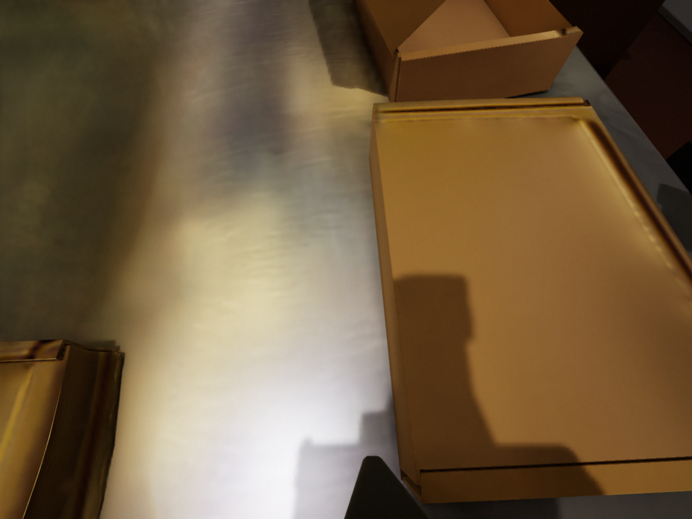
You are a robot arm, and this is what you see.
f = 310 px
Q1. Which is the far one, the closed cardboard box at (x=571, y=369) or pixel (x=351, y=8)?
A: pixel (x=351, y=8) B: the closed cardboard box at (x=571, y=369)
A1. A

Q2. I need to know: is pixel (x=243, y=305) nearer the camera than pixel (x=260, y=84) is?
A: Yes B: No
A2. A

Q3. Along the camera's depth axis, how much farther is pixel (x=540, y=55) than pixel (x=100, y=412)?
A: 3.0 inches B: 1.0 inches C: 1.8 inches
A3. A

Q4. At what distance from the camera does pixel (x=369, y=161) appear?
A: 3.5 inches B: 8.3 inches C: 5.4 inches
A4. B

Q5. Say whether pixel (x=498, y=41) is located less than 20 inches from the camera that shot this.
A: No B: Yes
A5. B

Q6. Taking depth into account, what's the distance between the closed cardboard box at (x=571, y=369) and pixel (x=260, y=84)?
A: 10.7 inches B: 47.7 inches C: 22.6 inches
A6. A

Q7. Say how far pixel (x=369, y=161) is from pixel (x=351, y=8).
A: 7.8 inches B: 3.8 inches
A7. A

